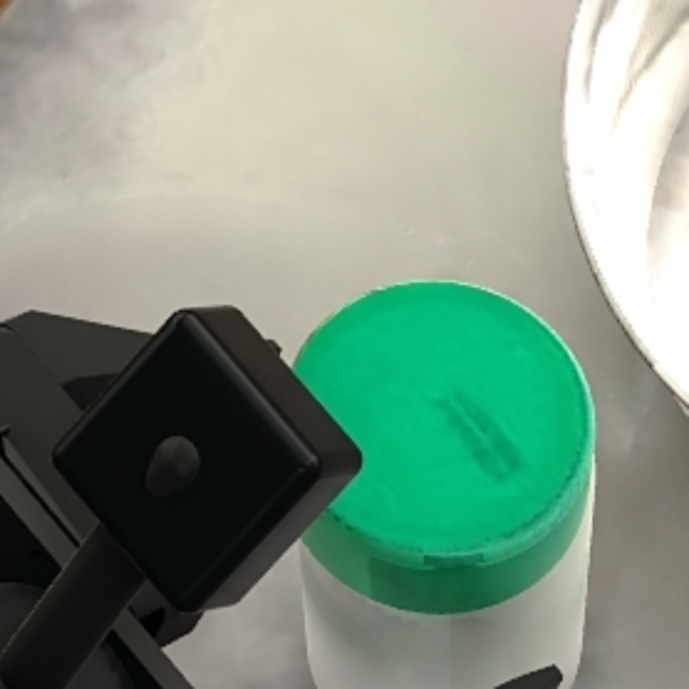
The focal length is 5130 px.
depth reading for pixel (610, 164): 110.4 cm.
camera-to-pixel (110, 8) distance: 121.5 cm.
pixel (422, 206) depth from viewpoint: 119.5 cm.
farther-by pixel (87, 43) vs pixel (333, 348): 19.2 cm.
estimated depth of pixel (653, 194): 116.8 cm.
